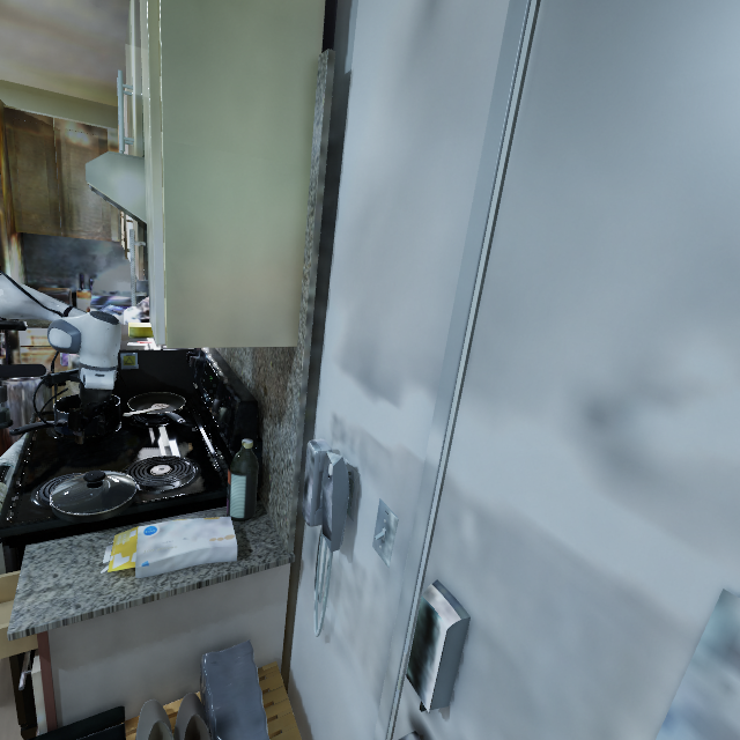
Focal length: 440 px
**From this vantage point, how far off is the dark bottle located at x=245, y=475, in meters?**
1.257m

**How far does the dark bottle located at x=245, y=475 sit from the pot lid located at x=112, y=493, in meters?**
0.352m

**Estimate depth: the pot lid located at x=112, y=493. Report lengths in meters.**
1.192m

